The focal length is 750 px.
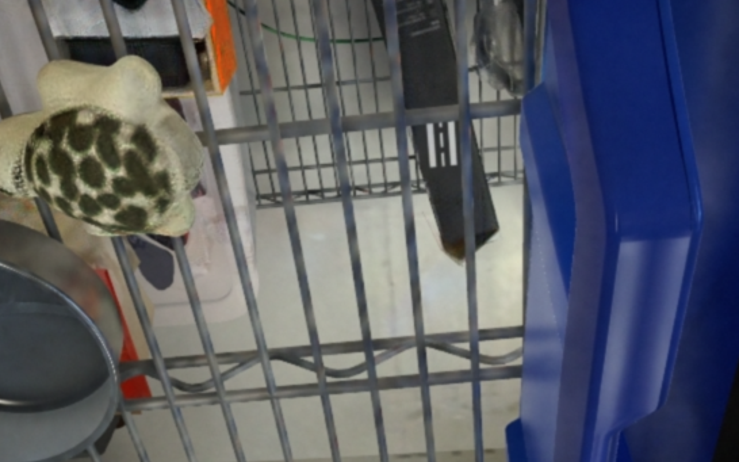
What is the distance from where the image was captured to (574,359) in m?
0.114

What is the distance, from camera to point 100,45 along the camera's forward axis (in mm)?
596

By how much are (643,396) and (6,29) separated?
0.665 metres

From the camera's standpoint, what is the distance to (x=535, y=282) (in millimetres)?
236

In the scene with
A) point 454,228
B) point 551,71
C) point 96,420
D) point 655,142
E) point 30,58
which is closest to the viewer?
point 655,142

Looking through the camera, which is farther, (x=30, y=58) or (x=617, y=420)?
(x=30, y=58)

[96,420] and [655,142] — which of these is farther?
[96,420]

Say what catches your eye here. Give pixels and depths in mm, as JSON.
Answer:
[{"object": "turtle plush", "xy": [126, 149], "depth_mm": 199}]

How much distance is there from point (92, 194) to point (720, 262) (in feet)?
0.646

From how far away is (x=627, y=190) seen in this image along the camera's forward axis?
93 mm

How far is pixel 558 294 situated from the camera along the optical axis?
14.7cm

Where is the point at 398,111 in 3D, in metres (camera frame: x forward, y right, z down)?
(0.227, 0.009, -0.036)

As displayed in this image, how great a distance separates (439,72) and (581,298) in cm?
62.8

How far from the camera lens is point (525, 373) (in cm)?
26.3

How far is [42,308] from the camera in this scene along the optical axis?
0.265 meters

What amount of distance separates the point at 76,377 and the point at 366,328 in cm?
11.2

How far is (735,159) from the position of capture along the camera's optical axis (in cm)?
22.5

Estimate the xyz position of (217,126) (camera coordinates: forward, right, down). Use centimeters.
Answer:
(68.5, -14.0, -9.6)
